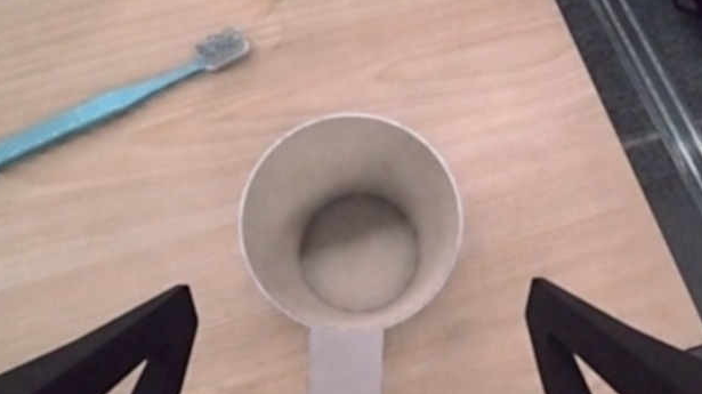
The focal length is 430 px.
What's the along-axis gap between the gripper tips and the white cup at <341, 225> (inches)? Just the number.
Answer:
4.4
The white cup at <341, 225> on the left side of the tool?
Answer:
Yes
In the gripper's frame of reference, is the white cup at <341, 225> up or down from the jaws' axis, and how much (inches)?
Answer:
down by 1.9
